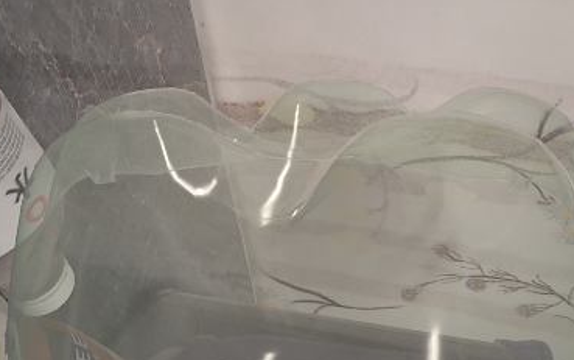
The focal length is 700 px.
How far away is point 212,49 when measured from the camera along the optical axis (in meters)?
0.59

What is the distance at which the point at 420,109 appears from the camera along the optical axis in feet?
1.93

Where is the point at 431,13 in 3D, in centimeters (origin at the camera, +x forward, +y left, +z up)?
(51.3, -10.8, 12.4)

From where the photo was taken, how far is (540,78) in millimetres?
530

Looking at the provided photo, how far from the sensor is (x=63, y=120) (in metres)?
0.38

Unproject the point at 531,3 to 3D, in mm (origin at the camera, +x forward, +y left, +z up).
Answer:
(484, -173, 124)

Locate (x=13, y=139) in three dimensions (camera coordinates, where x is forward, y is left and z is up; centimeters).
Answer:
(25.1, 9.7, 1.5)

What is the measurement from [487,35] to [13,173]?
0.38 m

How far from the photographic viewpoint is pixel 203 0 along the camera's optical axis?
555 millimetres

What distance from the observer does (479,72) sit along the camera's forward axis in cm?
54.2

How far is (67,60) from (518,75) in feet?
1.10

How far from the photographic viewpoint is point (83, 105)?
1.307 ft

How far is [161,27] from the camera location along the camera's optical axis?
46.7 centimetres

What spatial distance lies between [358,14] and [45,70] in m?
0.26

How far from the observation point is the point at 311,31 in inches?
21.85

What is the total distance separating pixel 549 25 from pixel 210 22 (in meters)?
0.26
